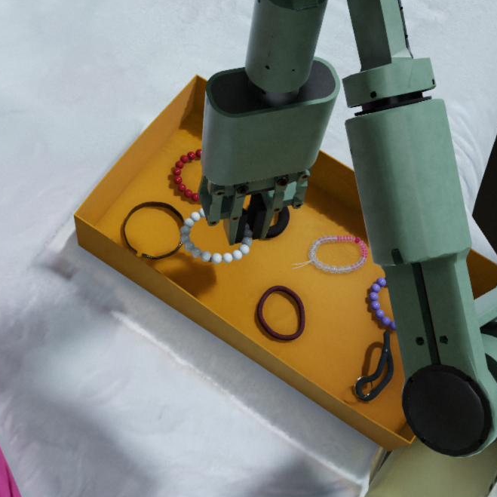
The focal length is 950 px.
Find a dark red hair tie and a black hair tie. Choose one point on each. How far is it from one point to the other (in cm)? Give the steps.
Dark red hair tie: at (264, 323), depth ≈ 90.4 cm
Black hair tie: at (369, 396), depth ≈ 88.2 cm
Offset across the image ≈ 11.7 cm
Depth offset = 90.4 - 88.2 = 2.2 cm
Distance = sqrt(offset across the image^2 + depth offset^2) = sqrt(11.7^2 + 2.2^2) = 11.9 cm
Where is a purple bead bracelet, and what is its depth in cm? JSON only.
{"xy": [379, 315], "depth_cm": 91.8}
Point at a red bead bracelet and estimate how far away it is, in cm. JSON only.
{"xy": [183, 157], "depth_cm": 97.3}
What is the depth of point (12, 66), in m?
1.079
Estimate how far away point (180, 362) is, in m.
0.896
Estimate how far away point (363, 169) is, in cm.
58.3
